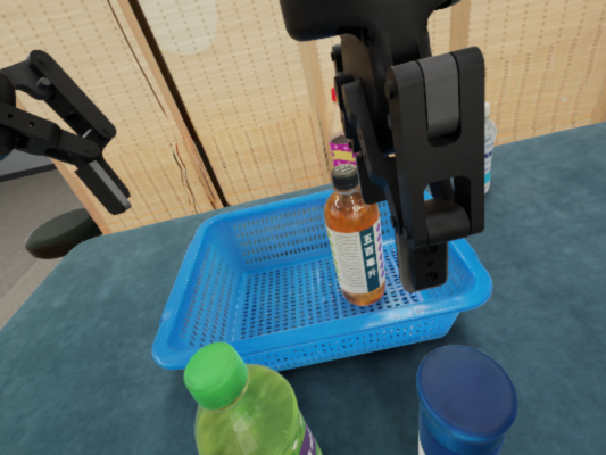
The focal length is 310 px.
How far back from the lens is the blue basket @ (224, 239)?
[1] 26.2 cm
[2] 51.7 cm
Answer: 2
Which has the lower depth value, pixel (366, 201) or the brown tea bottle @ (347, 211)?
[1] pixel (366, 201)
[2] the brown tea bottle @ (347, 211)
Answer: 1
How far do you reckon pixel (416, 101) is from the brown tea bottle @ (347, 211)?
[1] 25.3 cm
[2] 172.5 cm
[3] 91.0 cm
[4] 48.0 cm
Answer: 1
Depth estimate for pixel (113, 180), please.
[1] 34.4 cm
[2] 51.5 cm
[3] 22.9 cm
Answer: 3
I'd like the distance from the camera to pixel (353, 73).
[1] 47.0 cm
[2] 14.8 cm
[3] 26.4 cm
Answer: 2
